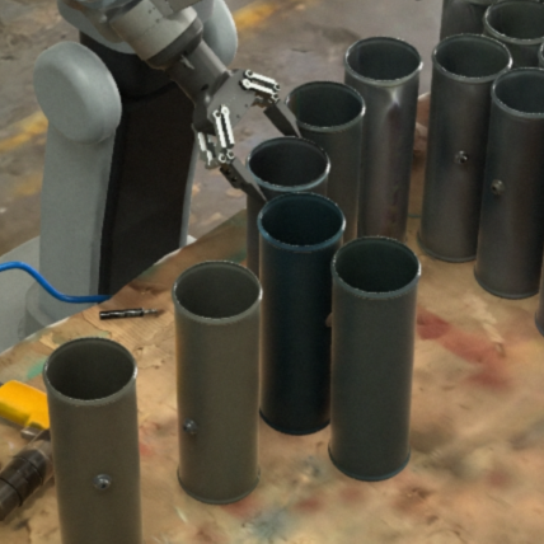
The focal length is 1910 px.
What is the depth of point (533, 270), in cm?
220.7
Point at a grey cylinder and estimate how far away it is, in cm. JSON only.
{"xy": [228, 333], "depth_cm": 184.2}
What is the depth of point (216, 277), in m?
1.906
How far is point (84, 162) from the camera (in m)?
2.658
